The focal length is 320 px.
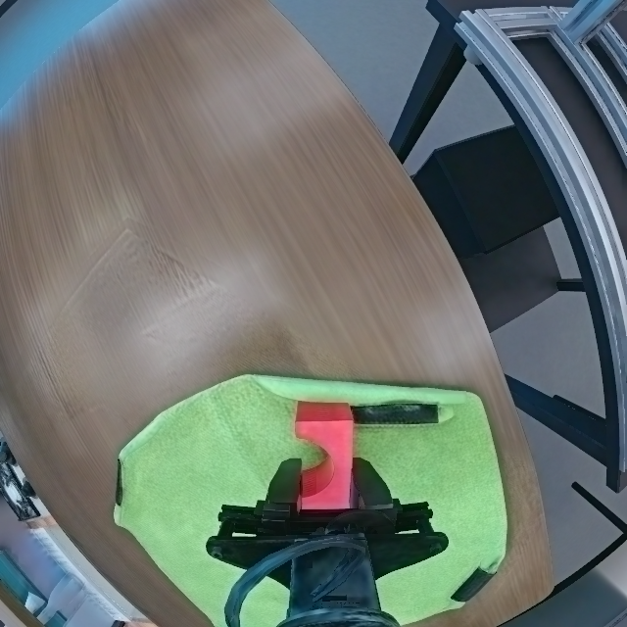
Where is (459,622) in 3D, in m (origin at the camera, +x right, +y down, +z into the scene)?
(0.155, 0.326, 0.194)

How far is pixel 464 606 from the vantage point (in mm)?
192

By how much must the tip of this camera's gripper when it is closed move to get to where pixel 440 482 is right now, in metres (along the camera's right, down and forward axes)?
(0.077, 0.018, 0.011)

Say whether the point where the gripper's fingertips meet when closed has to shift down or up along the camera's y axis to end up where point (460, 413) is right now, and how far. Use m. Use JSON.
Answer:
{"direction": "up", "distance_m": 0.032}

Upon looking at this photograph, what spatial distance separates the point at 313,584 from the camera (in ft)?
0.25

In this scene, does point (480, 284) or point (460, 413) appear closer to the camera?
point (460, 413)

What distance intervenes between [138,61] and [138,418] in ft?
0.89

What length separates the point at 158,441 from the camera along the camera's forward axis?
183mm

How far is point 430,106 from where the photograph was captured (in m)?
0.29

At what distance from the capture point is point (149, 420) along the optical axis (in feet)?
0.61

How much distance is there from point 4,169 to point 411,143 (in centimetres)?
50.4

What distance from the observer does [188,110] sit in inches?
6.65

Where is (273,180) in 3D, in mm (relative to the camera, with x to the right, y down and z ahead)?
(-23, -76, 171)

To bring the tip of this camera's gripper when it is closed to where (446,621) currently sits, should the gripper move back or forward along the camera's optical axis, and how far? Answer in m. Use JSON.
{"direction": "forward", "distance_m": 0.029}

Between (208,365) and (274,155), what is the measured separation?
0.13 metres

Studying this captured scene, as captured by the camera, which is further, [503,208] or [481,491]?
[503,208]

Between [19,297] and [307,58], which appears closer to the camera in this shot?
[307,58]

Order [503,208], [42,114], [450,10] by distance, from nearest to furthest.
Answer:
[450,10] < [42,114] < [503,208]

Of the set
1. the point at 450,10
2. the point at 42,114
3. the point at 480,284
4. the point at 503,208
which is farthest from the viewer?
the point at 480,284

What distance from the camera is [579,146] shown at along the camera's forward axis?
0.414 feet

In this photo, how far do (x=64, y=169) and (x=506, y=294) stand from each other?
89.3cm

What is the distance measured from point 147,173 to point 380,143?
148 millimetres

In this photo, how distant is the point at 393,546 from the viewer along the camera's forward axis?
101 mm

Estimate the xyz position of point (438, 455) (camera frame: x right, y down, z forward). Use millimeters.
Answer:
(78, 88, 174)

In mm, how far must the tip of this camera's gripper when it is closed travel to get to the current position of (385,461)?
41

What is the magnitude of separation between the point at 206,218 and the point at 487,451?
0.744ft

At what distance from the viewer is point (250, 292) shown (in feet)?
0.58
